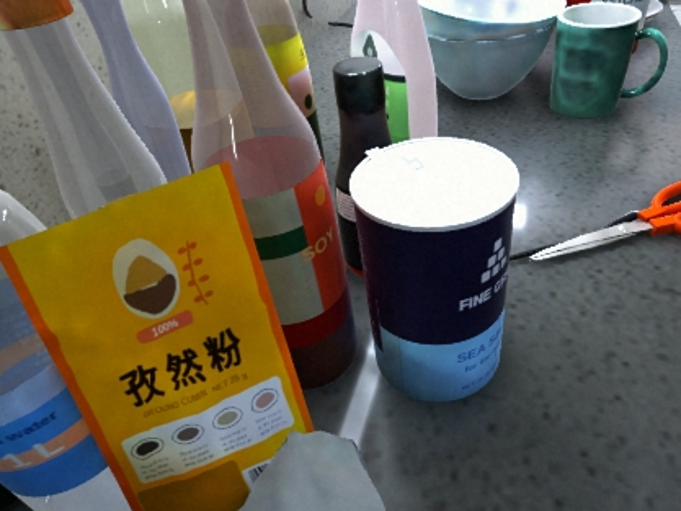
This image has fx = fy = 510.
The light blue bowl seen at [451, 62] is how far from the camera?
=> 59.1 cm
quick q: the surface at [525, 7] farther from cam than the surface at [124, 430]? Write 1 for yes and 0 for no.
=> 1
How far are the light blue bowl seen at [451, 62] and the surface at [273, 242] from each other?
=> 42.7 cm
Compare the surface at [626, 53] with the surface at [384, 133]: which one is closer to the camera?
=> the surface at [384, 133]
Say how far the surface at [525, 7] is from the surface at [591, 85].
=> 17.0 cm
Taking depth into account, what's the distance between the surface at [384, 133] and the surface at [137, 488]?
=> 25.4 cm
Who is nearer to the camera, the surface at [591, 85] or the surface at [137, 488]?
=> the surface at [137, 488]
Estimate the distance from the camera to the surface at [273, 242].
=> 26.0 cm
